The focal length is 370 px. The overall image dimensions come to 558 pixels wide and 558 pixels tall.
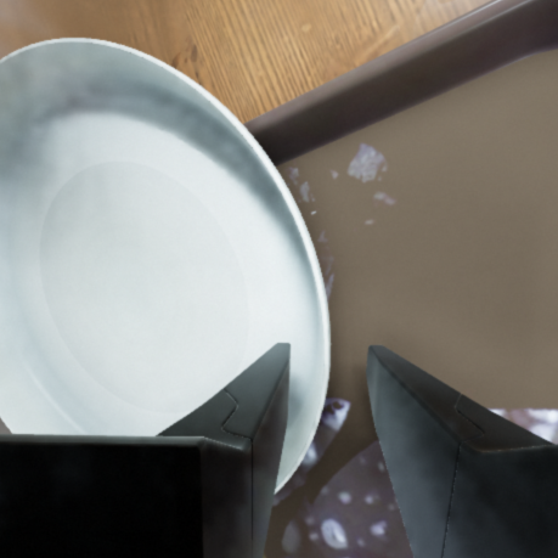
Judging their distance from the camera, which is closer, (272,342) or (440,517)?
(440,517)

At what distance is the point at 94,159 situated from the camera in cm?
15.1

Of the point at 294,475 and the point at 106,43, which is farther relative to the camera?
the point at 294,475

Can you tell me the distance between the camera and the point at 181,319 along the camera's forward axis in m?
0.155

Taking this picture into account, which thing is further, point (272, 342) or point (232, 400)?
point (272, 342)

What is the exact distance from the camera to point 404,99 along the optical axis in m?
0.109

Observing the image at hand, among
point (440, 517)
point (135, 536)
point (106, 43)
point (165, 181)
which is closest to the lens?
point (135, 536)

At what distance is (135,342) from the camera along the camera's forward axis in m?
0.170

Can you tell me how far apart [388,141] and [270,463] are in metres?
0.099

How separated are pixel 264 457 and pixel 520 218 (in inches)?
3.76

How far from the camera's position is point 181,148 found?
0.434ft

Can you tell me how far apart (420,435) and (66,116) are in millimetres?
167

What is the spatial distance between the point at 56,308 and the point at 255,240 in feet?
0.375

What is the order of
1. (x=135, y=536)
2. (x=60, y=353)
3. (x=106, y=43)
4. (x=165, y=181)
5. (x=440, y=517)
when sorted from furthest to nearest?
1. (x=60, y=353)
2. (x=165, y=181)
3. (x=106, y=43)
4. (x=440, y=517)
5. (x=135, y=536)

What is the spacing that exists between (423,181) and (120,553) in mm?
113

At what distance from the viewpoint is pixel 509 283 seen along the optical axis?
10.7 cm

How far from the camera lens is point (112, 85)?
13.5 cm

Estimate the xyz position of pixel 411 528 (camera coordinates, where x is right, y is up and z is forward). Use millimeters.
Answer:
(27, -50, 77)

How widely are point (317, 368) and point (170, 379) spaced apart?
7.4 cm

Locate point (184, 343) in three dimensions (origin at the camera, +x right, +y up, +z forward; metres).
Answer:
(-0.038, -0.025, 0.158)

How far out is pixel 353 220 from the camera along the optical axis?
126 mm

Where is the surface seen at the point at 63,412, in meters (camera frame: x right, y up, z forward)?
(-0.106, -0.065, 0.200)

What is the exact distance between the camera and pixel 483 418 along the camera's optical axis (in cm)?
6.5
